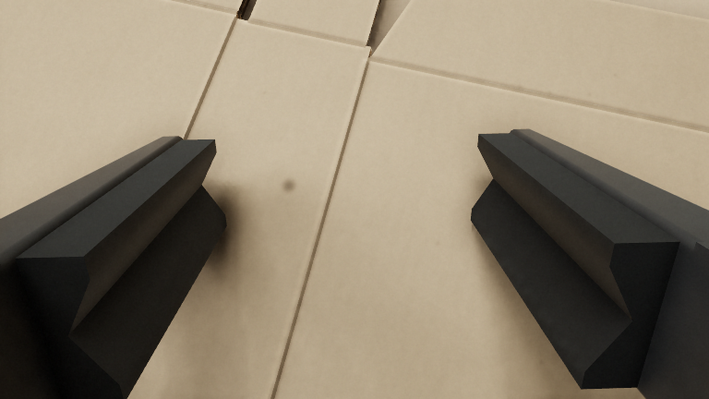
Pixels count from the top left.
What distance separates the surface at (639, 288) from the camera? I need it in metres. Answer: 0.052 m
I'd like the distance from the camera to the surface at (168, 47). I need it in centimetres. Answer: 12.4 cm
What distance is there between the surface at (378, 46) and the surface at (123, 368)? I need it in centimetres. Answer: 10.7 cm
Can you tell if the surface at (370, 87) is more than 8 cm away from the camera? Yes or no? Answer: yes
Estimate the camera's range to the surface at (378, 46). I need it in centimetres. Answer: 13.0 cm
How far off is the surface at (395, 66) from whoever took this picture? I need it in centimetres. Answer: 12.2 cm
